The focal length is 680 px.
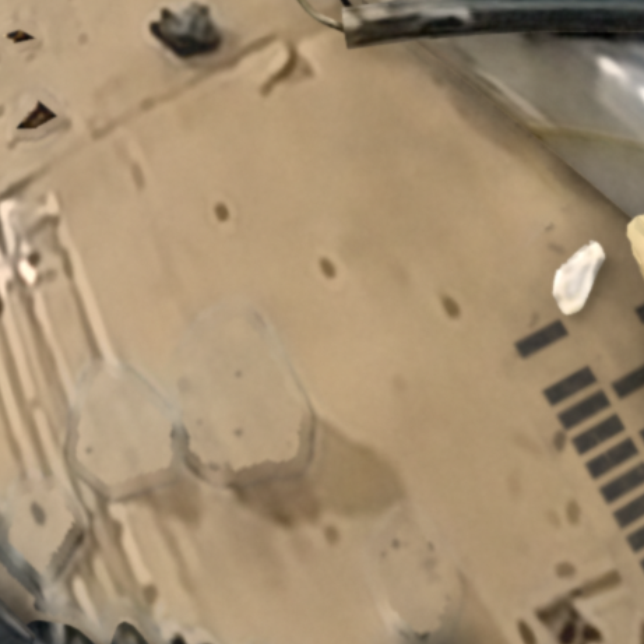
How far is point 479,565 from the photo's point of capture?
0.123 meters

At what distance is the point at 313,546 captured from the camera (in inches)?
5.13

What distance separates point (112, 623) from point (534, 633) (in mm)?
89

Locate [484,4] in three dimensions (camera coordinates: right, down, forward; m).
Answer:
(0.027, -0.058, 0.112)

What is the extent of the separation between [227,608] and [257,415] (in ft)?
0.132

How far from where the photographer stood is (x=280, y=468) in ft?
0.447

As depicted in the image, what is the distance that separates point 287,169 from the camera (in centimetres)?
15.8

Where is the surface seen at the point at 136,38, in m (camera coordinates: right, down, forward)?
(-0.054, -0.082, 0.182)

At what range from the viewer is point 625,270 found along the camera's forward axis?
137 mm

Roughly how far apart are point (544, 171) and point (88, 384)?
11.3 centimetres

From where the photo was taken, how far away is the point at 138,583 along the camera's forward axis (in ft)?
0.441

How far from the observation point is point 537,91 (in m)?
0.131

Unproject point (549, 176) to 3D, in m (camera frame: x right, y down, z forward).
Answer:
(0.050, -0.034, 0.146)

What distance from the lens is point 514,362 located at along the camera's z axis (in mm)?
135

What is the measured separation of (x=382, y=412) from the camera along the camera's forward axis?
0.136 meters

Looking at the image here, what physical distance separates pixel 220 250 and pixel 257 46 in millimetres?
59
